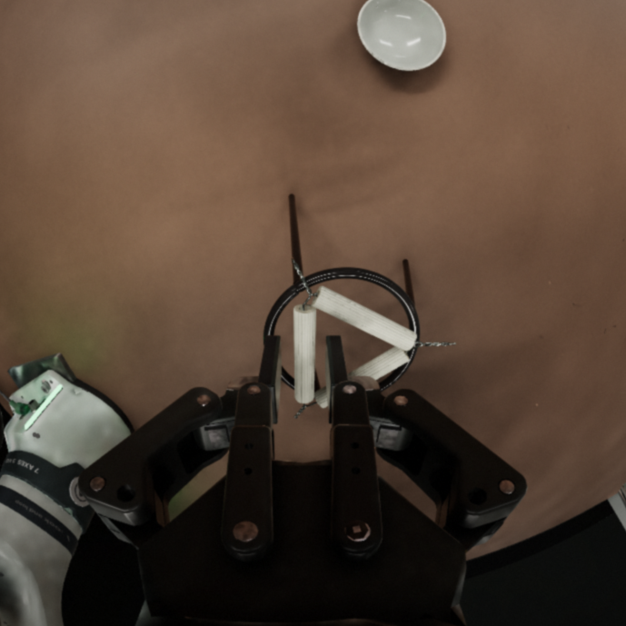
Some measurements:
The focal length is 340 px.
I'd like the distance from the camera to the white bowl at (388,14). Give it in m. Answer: 0.19 meters.
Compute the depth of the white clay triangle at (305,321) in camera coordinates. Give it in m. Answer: 0.16 meters.
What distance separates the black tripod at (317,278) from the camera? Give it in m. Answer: 0.16 meters.
